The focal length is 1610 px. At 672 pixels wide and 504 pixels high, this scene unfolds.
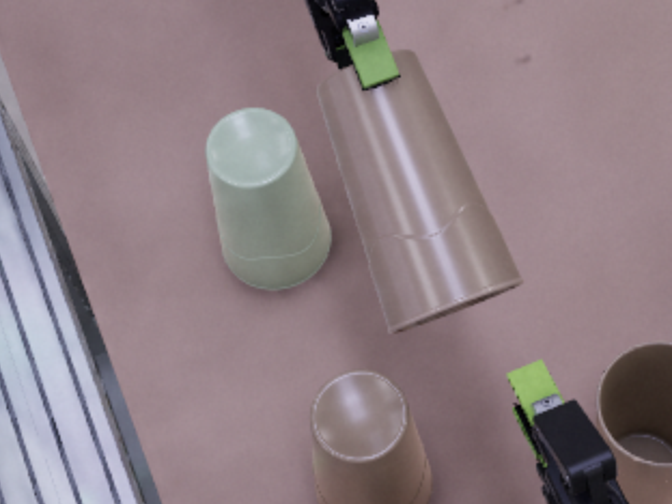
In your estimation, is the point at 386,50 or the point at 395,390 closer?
the point at 386,50

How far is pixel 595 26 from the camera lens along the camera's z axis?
4.528 feet

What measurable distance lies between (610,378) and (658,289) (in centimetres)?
19.8

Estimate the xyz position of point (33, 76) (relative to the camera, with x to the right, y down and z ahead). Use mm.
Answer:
(-260, -151, 1404)

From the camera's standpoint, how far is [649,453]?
1.213m

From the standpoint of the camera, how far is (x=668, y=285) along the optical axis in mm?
1274

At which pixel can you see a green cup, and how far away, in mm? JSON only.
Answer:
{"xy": [253, 147], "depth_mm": 1174}

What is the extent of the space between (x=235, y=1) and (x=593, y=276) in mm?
405

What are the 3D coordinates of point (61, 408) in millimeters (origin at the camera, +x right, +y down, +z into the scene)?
(-239, 136, 1422)

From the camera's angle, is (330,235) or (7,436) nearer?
(330,235)

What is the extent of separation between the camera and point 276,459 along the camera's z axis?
48.84 inches

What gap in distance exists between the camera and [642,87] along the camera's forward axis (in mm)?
1351

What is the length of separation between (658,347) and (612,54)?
364 millimetres

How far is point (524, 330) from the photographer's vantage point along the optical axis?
1.268 metres

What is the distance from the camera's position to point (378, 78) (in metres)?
0.965

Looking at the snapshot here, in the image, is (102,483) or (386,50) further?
(102,483)

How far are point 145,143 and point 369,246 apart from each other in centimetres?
43.5

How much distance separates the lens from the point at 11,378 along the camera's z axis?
143.8cm

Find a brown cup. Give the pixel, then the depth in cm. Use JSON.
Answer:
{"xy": [412, 212], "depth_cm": 95.9}
